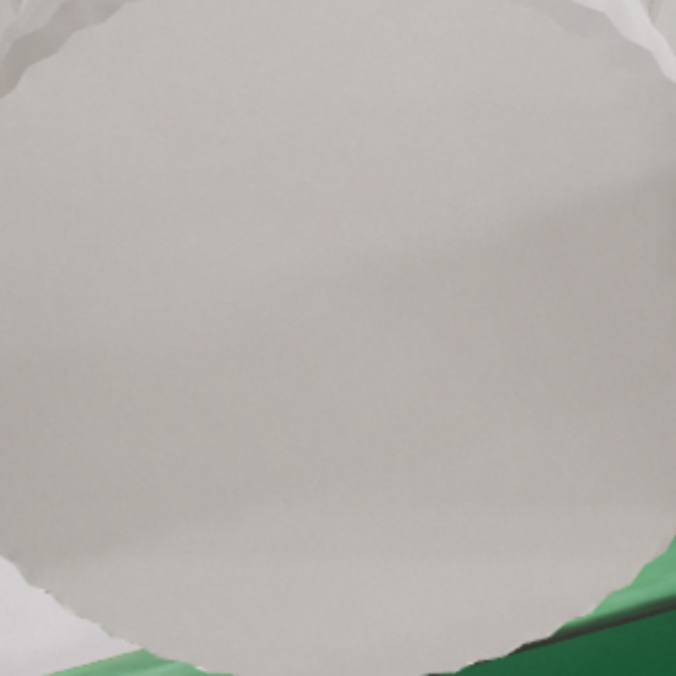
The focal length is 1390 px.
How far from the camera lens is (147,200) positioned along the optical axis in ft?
0.186

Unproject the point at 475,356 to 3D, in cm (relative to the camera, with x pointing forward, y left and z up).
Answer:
(6.0, -0.6, -0.1)

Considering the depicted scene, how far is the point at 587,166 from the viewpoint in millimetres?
56

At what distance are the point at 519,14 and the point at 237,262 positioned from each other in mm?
16

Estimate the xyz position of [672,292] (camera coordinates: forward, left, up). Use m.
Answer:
(0.059, -0.014, 0.002)

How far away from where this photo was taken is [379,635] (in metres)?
0.068

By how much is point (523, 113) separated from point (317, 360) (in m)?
0.014

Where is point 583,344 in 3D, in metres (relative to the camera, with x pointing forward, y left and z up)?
(0.060, -0.011, 0.000)

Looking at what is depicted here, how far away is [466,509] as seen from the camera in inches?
2.54

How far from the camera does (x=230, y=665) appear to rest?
6.9cm

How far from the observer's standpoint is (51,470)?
0.209 feet

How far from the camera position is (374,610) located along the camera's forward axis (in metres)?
0.067

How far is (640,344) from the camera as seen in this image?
0.060 m

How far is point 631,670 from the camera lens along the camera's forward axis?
1.226ft
